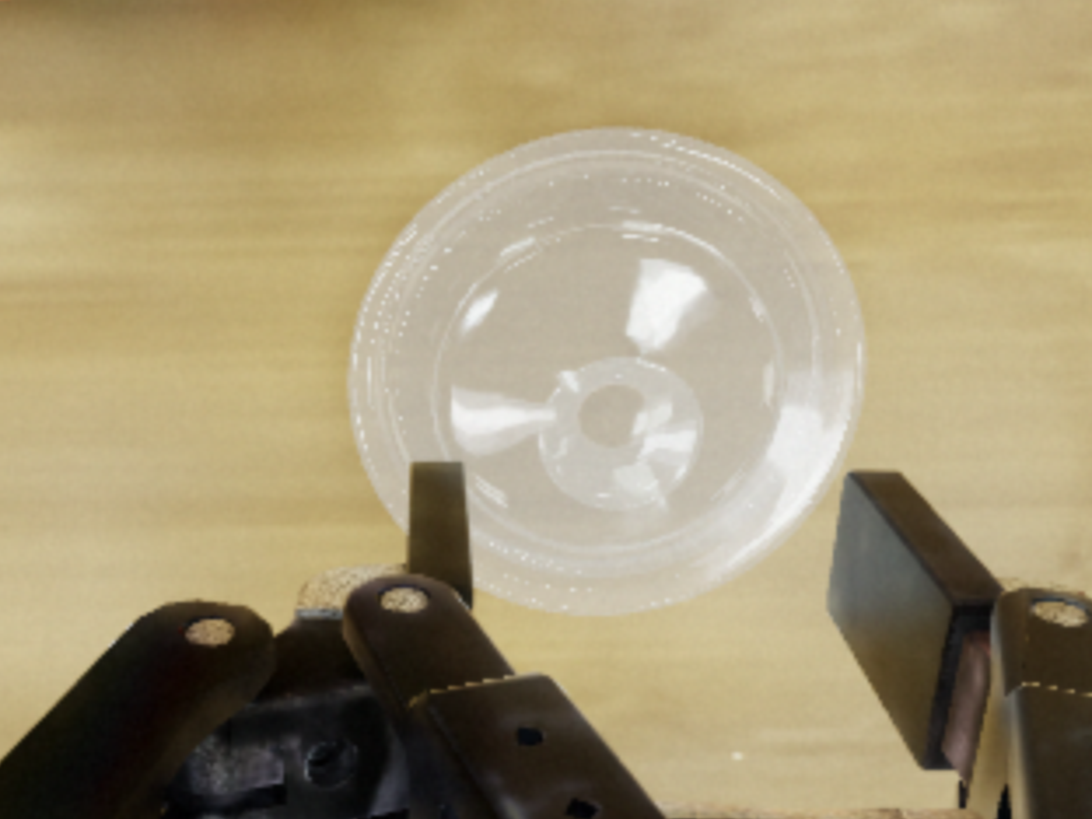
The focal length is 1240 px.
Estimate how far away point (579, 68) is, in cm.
21.5
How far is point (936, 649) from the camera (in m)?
0.134
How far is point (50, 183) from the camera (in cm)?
22.5
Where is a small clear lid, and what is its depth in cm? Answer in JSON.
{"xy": [649, 467], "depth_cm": 20.6}
